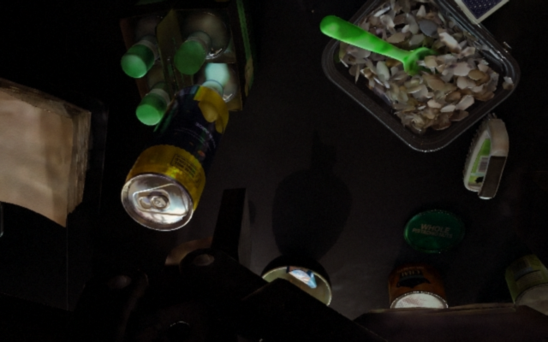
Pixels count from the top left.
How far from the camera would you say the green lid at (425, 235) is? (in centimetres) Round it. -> Roughly 73cm.
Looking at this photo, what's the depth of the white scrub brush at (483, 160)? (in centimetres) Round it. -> Roughly 62cm.
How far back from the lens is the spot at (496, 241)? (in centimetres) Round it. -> Roughly 73cm.
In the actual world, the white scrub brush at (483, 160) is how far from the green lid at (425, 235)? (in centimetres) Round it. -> Roughly 16cm.
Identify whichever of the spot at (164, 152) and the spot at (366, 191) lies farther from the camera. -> The spot at (366, 191).
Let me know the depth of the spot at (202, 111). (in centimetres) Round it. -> Roughly 42cm.
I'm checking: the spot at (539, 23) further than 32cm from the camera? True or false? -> True.
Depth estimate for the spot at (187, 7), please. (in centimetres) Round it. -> Roughly 48cm.
